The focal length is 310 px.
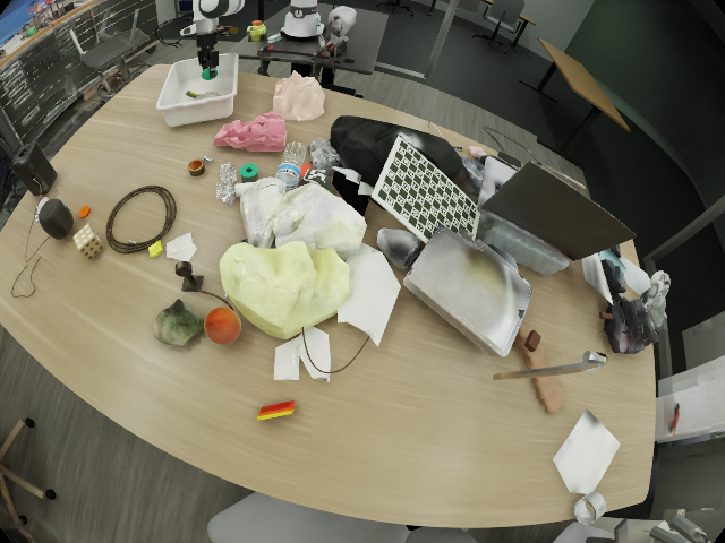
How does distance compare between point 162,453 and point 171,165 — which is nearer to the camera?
point 171,165

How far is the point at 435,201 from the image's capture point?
71.3 cm

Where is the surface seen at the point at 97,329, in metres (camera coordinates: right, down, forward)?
(-0.596, 0.132, 0.500)

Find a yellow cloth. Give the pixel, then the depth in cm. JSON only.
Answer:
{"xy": [262, 281], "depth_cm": 48.2}

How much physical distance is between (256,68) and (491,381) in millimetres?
2884

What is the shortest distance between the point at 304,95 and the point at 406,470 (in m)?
1.051

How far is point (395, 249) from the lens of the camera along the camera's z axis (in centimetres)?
67.8

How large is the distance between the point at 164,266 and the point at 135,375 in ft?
0.837

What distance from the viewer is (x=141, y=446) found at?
0.917 metres

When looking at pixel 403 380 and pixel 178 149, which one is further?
pixel 178 149

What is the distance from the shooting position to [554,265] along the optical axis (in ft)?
2.462

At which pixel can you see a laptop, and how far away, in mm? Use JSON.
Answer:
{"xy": [526, 197], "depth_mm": 591}

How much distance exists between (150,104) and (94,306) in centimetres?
78.5

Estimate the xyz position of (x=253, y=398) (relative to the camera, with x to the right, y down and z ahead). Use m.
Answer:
(-0.212, 0.247, 0.532)

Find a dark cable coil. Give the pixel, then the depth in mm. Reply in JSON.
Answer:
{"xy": [139, 247], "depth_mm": 599}

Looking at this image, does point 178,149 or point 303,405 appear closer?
point 303,405

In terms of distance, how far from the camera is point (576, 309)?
799mm

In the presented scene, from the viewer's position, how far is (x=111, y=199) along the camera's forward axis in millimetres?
639

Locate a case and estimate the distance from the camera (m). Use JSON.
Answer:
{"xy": [485, 294], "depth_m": 0.638}

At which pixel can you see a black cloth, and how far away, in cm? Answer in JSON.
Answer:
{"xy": [357, 154], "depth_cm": 72.6}

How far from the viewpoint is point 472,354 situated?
0.666 metres

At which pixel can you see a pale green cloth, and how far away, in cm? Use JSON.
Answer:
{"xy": [332, 216], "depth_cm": 62.2}

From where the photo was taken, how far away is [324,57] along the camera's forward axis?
1.015m
